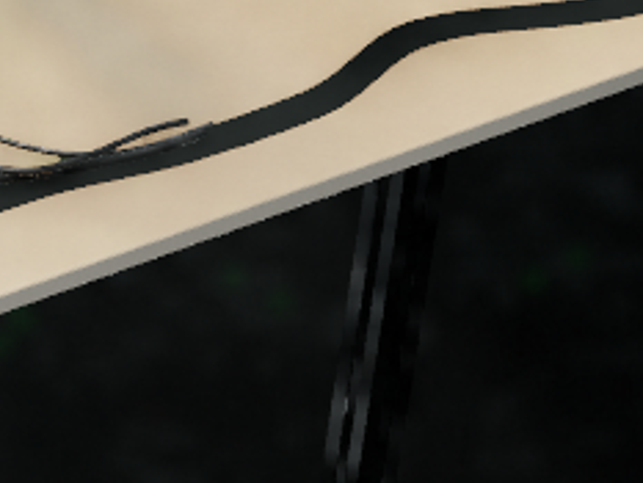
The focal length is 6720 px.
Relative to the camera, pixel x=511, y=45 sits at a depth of 15 feet.
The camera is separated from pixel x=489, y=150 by 19 feet.
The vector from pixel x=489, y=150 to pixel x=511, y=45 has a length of 4 feet.
